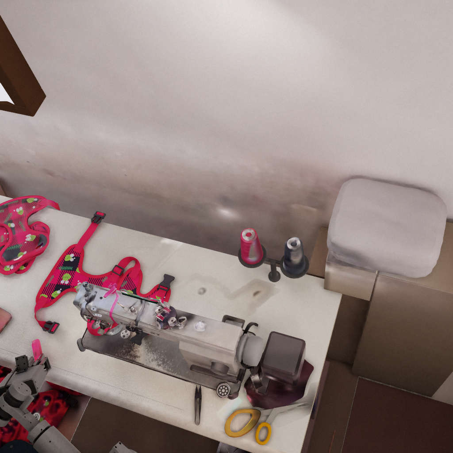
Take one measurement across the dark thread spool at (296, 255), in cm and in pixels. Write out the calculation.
Real span ≈ 5.3 cm
Edges: (284, 255), (304, 255)
Apparent span = 304 − 284 = 20 px
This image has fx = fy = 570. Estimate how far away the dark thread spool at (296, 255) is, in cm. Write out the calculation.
Distance = focal length × real span / apparent span = 570 × 5.3 / 20 = 151.1 cm
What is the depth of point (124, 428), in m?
2.24
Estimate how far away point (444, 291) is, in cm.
139.4
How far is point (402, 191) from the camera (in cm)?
140.3
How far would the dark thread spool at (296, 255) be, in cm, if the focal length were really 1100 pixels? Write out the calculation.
Distance = focal length × real span / apparent span = 1100 × 5.3 / 20 = 291.5 cm
